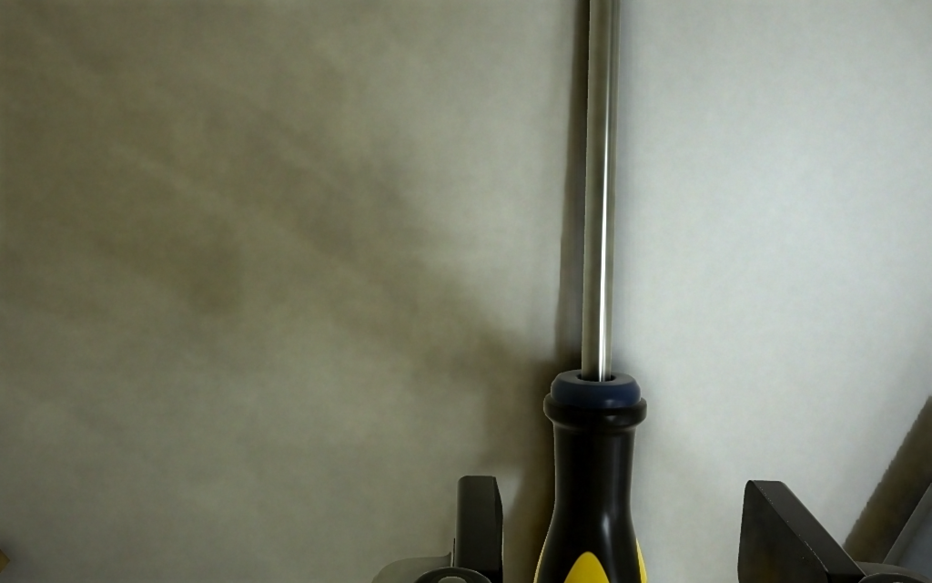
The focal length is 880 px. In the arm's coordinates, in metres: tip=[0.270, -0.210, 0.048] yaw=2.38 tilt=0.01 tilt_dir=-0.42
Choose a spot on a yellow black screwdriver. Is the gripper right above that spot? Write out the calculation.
Yellow black screwdriver: at (594, 416)
Going straight down, the gripper lands at: (594, 465)
Gap right in the picture ~ -0.001 m
Gap up in the picture ~ 0.013 m
Picture right, in the arm's axes = (cos(yaw), sin(yaw)) = (cos(2.38), sin(2.38)) = (-0.724, 0.690)
Picture up, in the arm's axes = (-sin(yaw), cos(yaw)) = (-0.690, -0.724)
Move = gap right * picture right + gap up * picture up = -0.001 * (-0.724, 0.690) + 0.013 * (-0.690, -0.724) = (-0.008, -0.010) m
New position = tip + move = (0.270, -0.210) + (-0.008, -0.010) = (0.262, -0.220) m
Length of the move = sqrt((-0.008)**2 + (-0.010)**2) = 0.013 m
Lined up (within 0.02 m)? 0.013 < 0.02, so yes
